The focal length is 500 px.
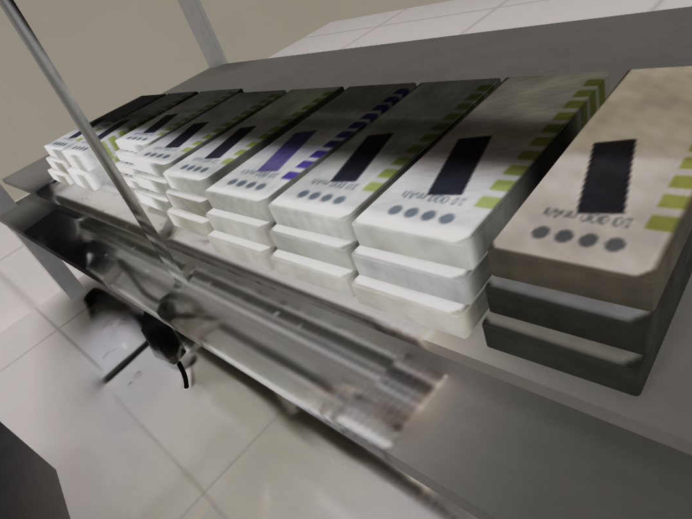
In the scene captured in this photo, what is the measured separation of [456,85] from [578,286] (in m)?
0.276

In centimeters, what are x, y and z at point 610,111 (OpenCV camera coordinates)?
(17.1, -9.6, 31.7)

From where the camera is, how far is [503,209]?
0.280 m

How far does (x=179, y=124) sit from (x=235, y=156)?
0.219 m

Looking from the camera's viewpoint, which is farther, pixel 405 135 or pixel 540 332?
pixel 405 135

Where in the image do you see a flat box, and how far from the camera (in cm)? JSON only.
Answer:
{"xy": [504, 333], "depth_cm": 25.2}

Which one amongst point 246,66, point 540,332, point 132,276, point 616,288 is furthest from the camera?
point 246,66

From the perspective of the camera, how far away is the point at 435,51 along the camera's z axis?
2.392 feet

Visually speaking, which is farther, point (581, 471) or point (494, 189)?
point (494, 189)

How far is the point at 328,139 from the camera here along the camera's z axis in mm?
439

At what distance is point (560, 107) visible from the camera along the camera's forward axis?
0.344 m

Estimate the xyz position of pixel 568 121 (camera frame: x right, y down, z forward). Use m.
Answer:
(0.147, -0.091, 0.325)

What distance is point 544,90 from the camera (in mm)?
375

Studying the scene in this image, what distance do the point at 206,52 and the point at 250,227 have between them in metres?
0.971

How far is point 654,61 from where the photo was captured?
0.472 m

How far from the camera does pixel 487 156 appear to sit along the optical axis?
0.323 meters

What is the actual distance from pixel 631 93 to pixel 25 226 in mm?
913

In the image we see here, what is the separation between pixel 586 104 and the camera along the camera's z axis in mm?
341
